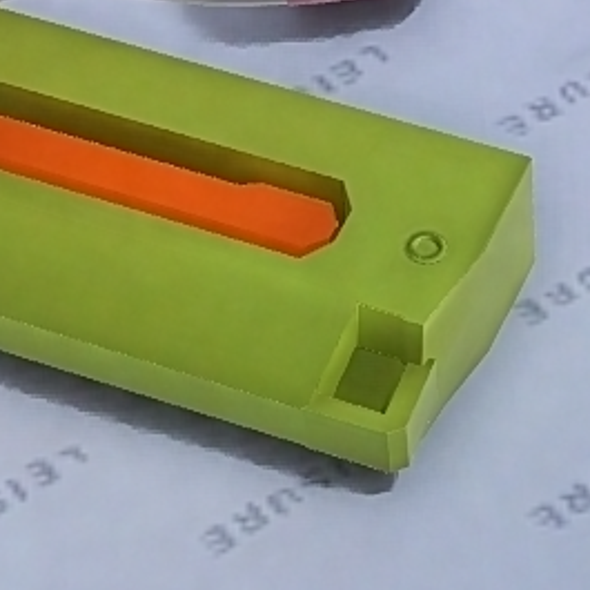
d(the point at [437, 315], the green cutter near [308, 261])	0.015 m
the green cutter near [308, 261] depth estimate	0.386 m
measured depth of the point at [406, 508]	0.386 m
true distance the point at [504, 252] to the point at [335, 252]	0.019 m
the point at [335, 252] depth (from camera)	0.386 m
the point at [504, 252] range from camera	0.393 m
